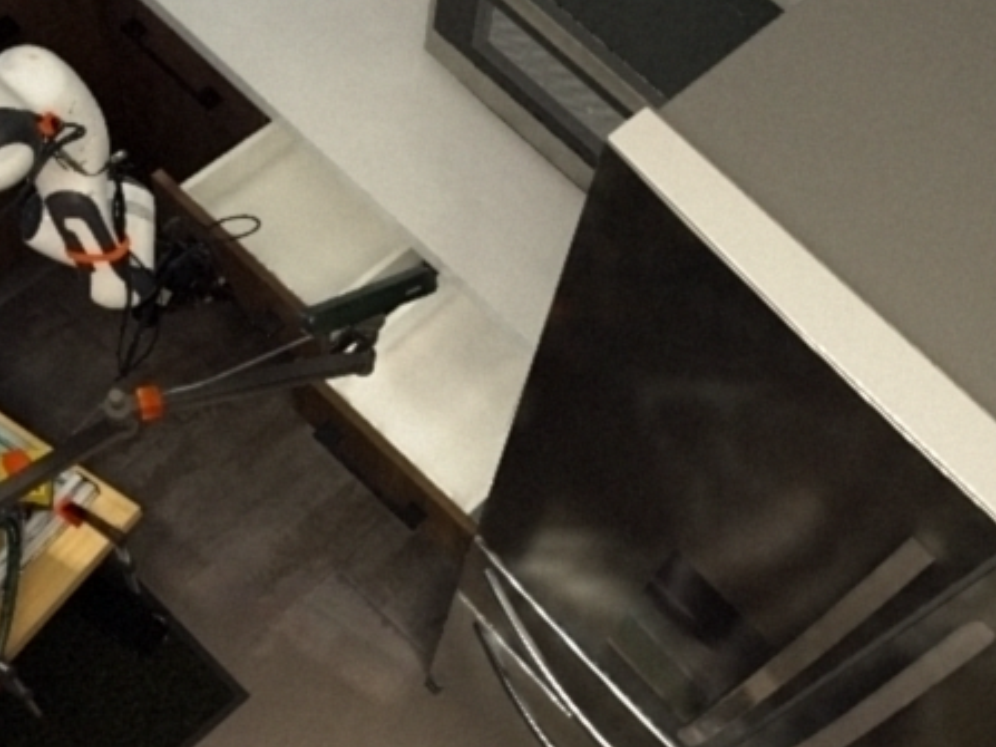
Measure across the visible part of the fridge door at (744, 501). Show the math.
True size: about 44.9 cm
Edge pixels: (545, 321), (887, 630)
Apparent size = sqrt((887 - 545)^2 + (630 - 321)^2) = 461 px
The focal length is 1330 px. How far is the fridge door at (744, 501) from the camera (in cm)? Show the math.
Depth = focal length * true size / apparent size = 1330 * 44.9 / 461 = 129.5 cm
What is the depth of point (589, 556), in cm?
162.0
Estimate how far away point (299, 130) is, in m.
2.128
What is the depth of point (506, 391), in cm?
219.0
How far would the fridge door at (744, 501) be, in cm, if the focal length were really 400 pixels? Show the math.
Depth = focal length * true size / apparent size = 400 * 44.9 / 461 = 39.0 cm
